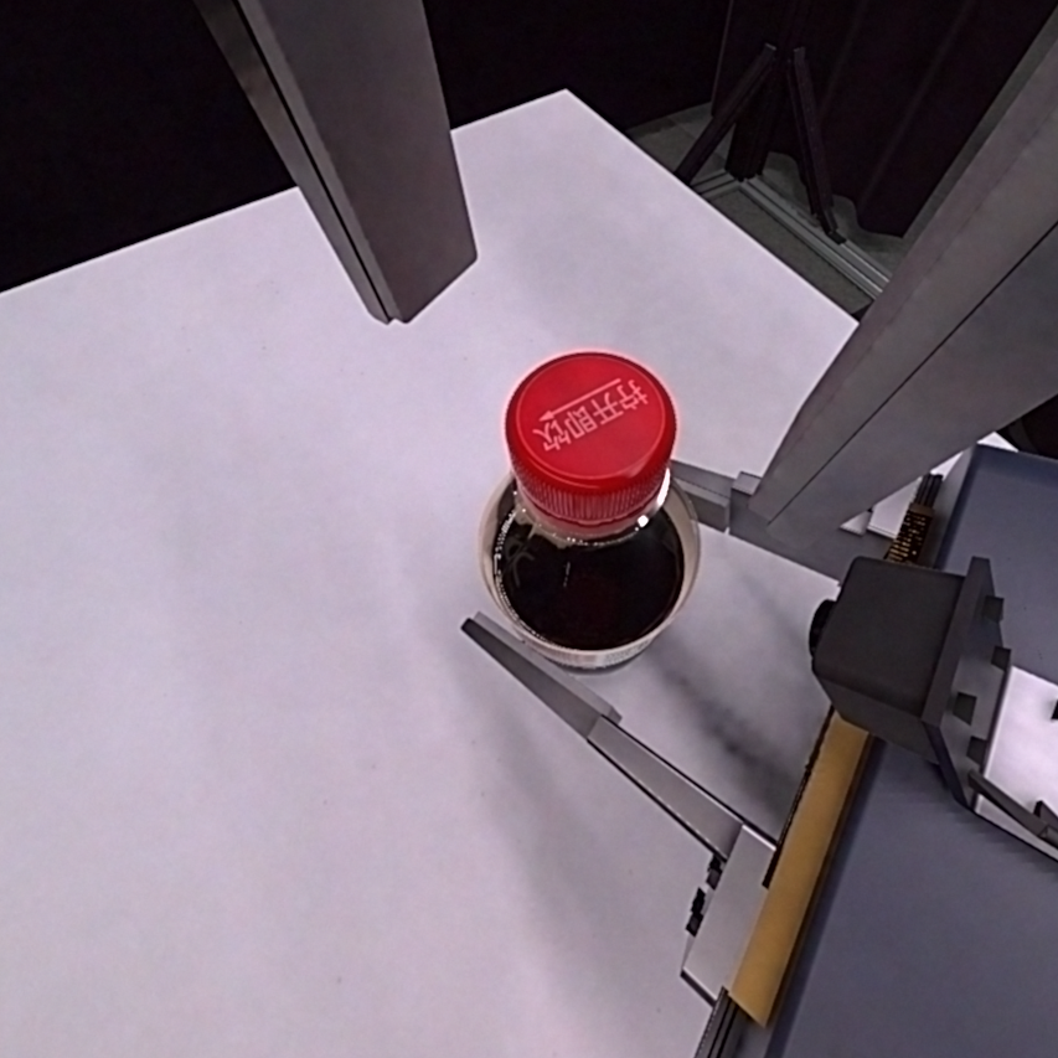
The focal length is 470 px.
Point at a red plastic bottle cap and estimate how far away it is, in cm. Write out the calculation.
Location: (582, 409)
Edge pixels: (505, 415), (670, 456)
Apparent size = √((670 - 505)² + (456 - 415)²) = 170 px
Real size ≈ 2.8 cm
Depth = focal length × real size / apparent size = 470 × 2.8 / 170 = 7.7 cm
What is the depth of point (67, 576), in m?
0.241
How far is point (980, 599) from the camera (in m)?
0.069
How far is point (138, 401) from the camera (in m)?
0.292
